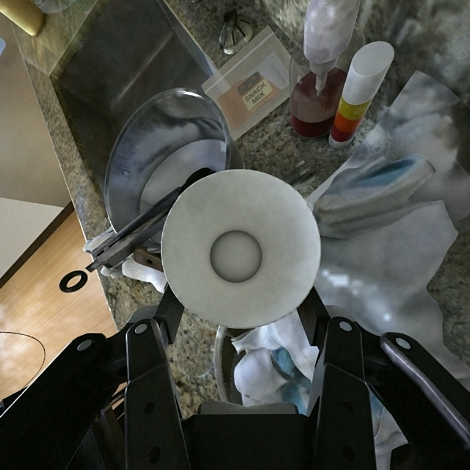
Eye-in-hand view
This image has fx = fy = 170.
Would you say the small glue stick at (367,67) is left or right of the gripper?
Right.
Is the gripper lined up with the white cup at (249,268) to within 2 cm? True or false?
False.
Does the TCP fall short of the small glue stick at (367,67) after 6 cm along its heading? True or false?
True.
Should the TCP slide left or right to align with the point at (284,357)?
Right.
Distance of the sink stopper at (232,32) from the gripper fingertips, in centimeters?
42.1 cm.
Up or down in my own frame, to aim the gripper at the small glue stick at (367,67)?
Up.
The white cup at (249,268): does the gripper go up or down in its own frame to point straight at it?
Down.
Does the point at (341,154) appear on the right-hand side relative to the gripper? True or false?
True.
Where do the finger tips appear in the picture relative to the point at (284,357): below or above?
Above.
